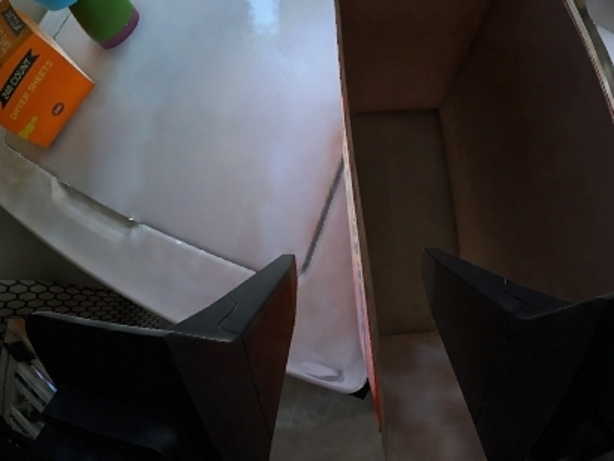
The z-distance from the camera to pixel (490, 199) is 21.5 cm.
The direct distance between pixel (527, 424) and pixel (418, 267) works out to 25.5 cm.
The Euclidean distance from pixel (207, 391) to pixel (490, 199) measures 22.4 cm.
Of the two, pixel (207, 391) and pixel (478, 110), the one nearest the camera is pixel (207, 391).
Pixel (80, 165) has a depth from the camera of 35.5 cm.
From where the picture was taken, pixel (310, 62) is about 33.3 cm away.
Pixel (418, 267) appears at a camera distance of 29.8 cm.
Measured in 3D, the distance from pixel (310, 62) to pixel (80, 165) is 30.0 cm.
